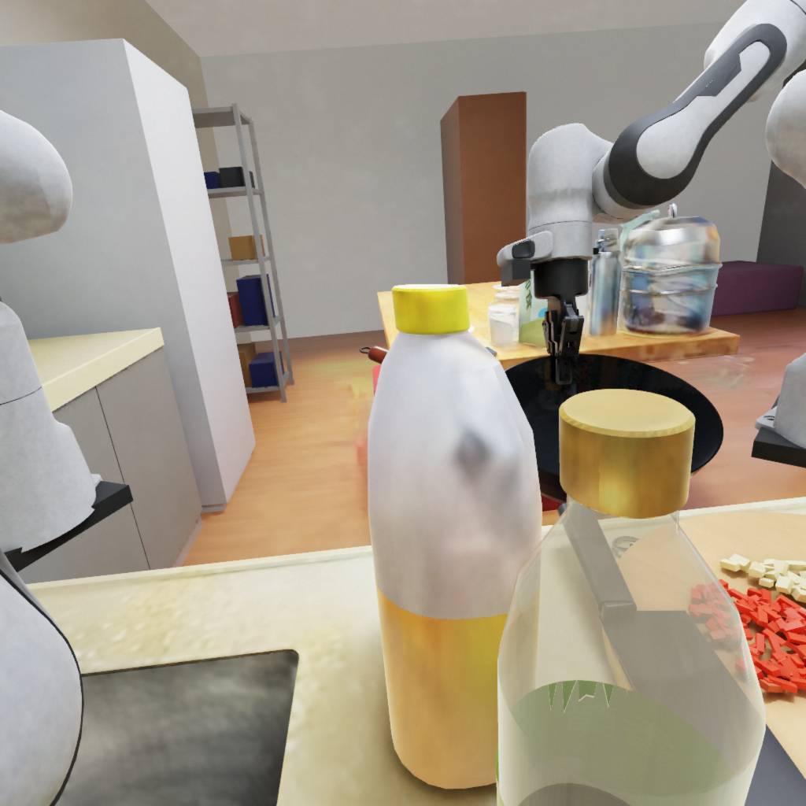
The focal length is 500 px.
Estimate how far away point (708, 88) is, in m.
0.584
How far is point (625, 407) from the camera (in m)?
0.140
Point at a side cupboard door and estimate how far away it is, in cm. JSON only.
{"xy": [156, 490], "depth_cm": 163.2}
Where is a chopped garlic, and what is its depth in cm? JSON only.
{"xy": [787, 586], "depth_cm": 33.9}
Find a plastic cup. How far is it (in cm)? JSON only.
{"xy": [500, 323], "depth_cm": 142.9}
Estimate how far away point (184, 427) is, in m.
1.999
